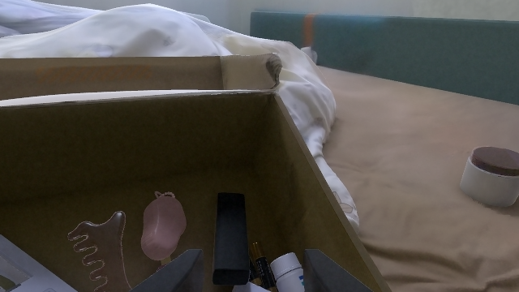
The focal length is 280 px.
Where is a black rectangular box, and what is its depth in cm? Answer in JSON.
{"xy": [229, 233], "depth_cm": 22.9}
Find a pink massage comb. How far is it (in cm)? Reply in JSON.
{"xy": [103, 237], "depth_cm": 22.9}
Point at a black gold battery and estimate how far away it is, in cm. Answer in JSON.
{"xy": [263, 270], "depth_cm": 23.9}
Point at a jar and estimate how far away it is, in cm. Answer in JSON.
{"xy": [487, 189], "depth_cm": 38.3}
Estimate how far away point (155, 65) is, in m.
0.372
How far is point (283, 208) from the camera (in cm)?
26.5
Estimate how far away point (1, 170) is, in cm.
21.1
